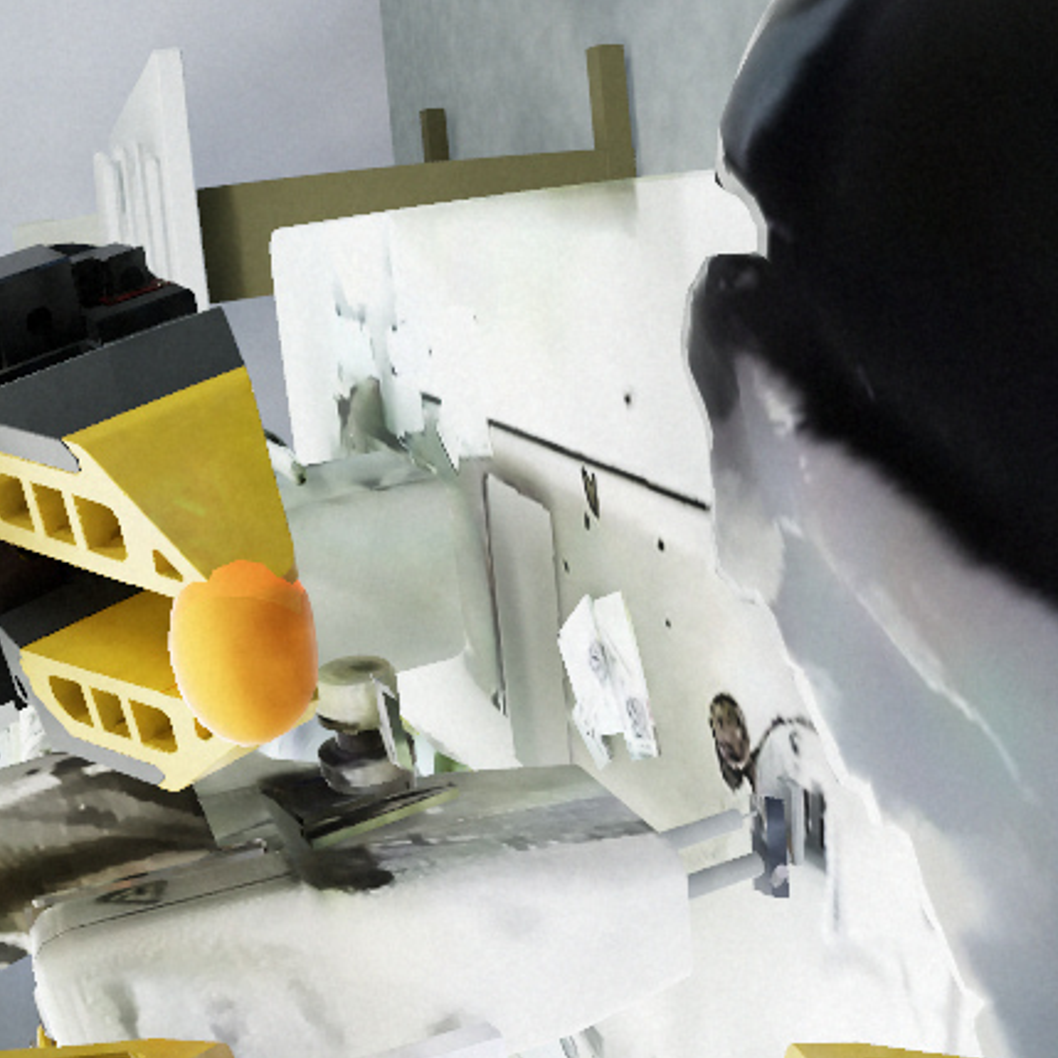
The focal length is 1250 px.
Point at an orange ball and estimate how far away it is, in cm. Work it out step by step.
Position in the image: (240, 686)
Endpoints: (244, 560), (244, 747)
Apparent size = 747 - 560 = 187 px
True size ≈ 3.0 cm
Distance from the camera = focal length * true size / apparent size = 1250 * 3.0 / 187 = 20.1 cm
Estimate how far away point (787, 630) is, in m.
0.341
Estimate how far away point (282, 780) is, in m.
0.358
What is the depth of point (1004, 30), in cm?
22.7
